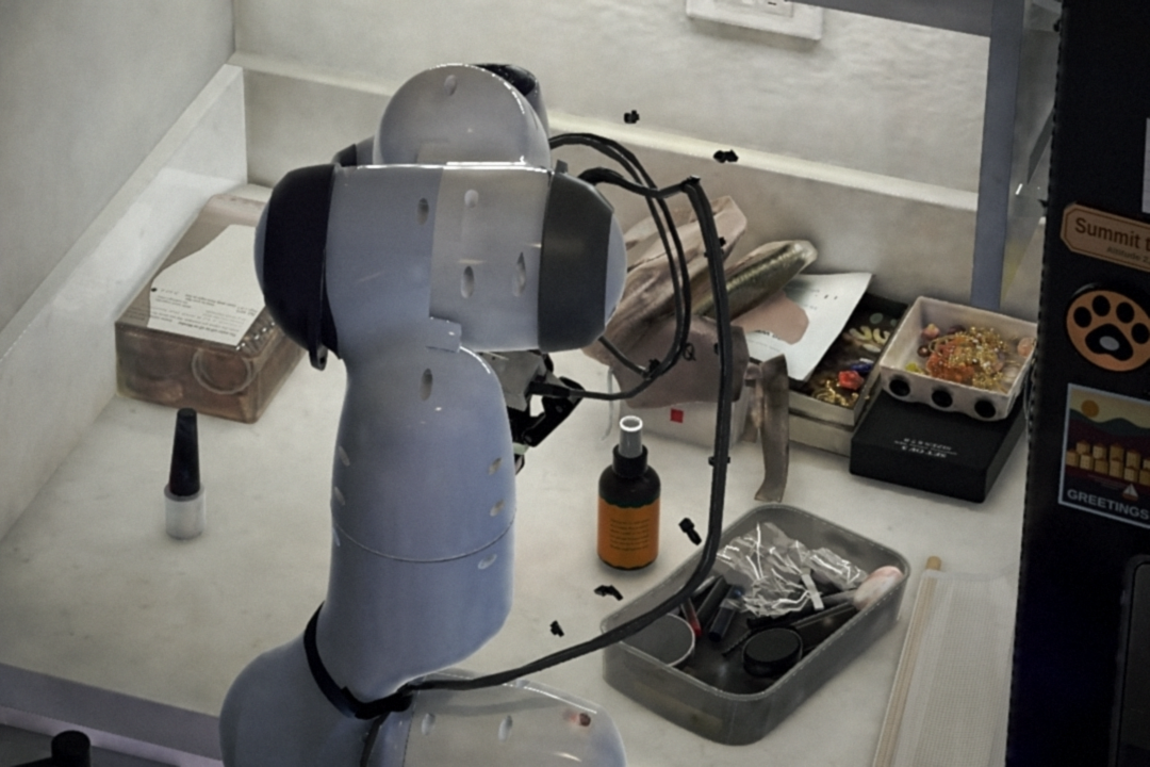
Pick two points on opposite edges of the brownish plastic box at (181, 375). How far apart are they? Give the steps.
Physical span ≈ 13.9 cm
Edge pixels: (116, 375), (288, 377)
Span in the image = √((288 - 116)² + (377 - 375)²) = 172 px
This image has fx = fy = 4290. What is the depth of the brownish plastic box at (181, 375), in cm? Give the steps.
Distance = focal length × physical span / span in the image = 4290 × 13.9 / 172 = 346.7 cm
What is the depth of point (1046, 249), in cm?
255.9
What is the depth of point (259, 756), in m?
2.64
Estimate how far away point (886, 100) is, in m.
3.42
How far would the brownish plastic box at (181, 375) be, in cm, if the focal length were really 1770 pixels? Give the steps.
Distance = focal length × physical span / span in the image = 1770 × 13.9 / 172 = 143.0 cm
